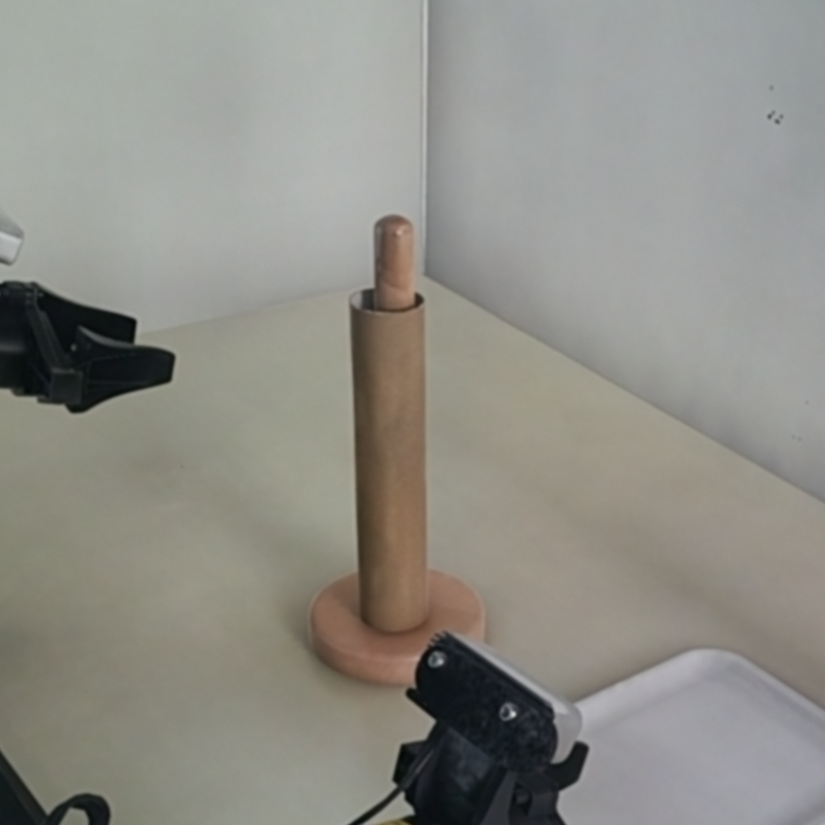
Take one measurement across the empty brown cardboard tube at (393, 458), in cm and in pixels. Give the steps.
Real size ≈ 5.0 cm
Edges: (353, 460), (426, 458)
Size in pixels = √((426 − 353)² + (460 − 458)²) = 73 px
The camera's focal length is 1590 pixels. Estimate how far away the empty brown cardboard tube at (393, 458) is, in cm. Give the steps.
Depth = focal length × real size / size in pixels = 1590 × 5.0 / 73 = 108.9 cm
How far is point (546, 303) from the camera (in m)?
1.658
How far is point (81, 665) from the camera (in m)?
1.128
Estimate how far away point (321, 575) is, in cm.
125.0
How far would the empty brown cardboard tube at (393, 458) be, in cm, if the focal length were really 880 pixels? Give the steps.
Depth = focal length × real size / size in pixels = 880 × 5.0 / 73 = 60.3 cm
